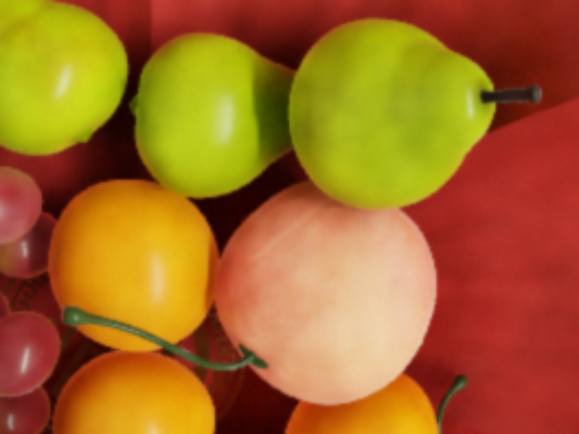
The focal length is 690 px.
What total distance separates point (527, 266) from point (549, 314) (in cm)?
1.2

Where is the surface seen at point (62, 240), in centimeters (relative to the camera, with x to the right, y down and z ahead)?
(-4.1, 0.5, 12.1)

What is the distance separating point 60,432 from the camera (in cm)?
13.1

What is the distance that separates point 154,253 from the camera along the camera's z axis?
0.387ft

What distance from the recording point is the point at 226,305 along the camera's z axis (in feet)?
0.395

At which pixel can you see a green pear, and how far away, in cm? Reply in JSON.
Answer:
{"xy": [354, 143], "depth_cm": 10.3}

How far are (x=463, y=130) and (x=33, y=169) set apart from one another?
0.094 meters

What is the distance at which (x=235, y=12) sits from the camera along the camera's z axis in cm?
13.0

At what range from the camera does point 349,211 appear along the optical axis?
0.118 metres

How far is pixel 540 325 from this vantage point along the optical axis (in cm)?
14.2

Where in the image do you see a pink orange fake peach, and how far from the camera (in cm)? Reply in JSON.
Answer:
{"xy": [338, 277], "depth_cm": 11.3}

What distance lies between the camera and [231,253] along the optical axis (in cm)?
12.3

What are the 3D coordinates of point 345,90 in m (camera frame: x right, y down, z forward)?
(0.009, -0.019, 0.103)

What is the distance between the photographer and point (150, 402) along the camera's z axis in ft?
0.424
